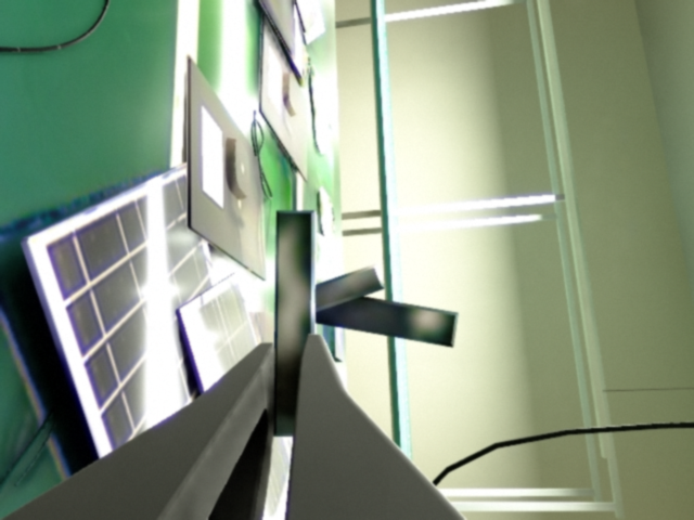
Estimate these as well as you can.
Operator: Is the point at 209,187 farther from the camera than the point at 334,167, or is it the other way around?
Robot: point at 334,167
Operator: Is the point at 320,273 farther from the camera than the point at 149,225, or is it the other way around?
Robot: point at 320,273
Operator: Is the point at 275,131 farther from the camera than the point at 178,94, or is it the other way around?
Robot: point at 275,131
